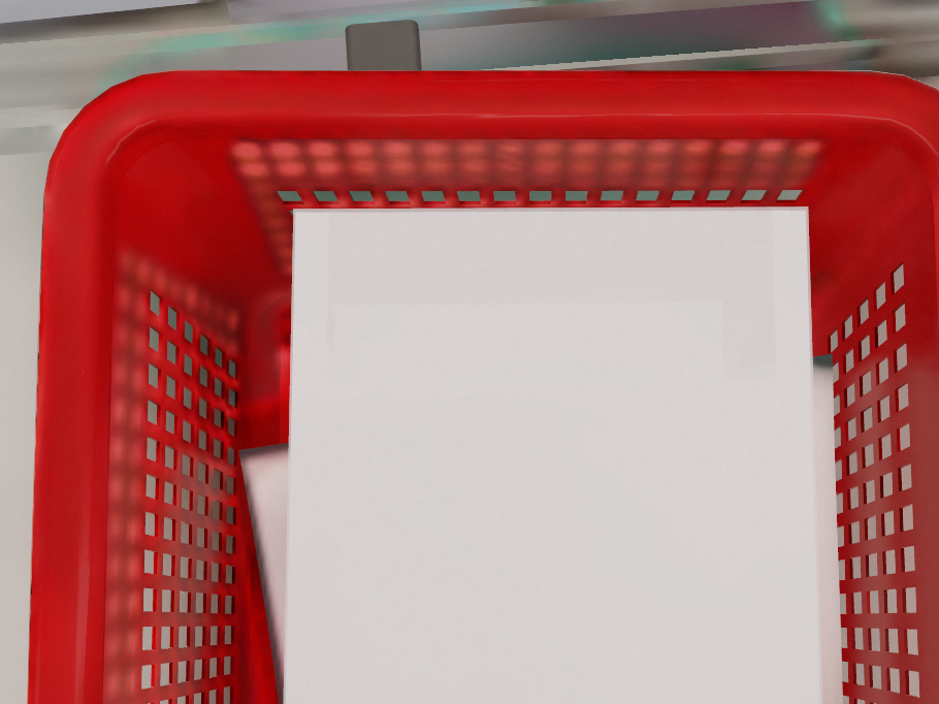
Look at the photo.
Determine the lateral and vertical displacement of the end effector required to align it with the red basket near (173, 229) in the end effector's frame. Use mm. Answer in a sentence.
Answer: The lateral and vertical move bringing the gripper in line with the red basket is 80 millimetres left and 71 millimetres up.
How far to go forward till I'm level with the red basket in mm? Answer in a sentence.
Answer: Along the gripper's pointing direction, the red basket lies ahead of the fingertips by 73 millimetres.
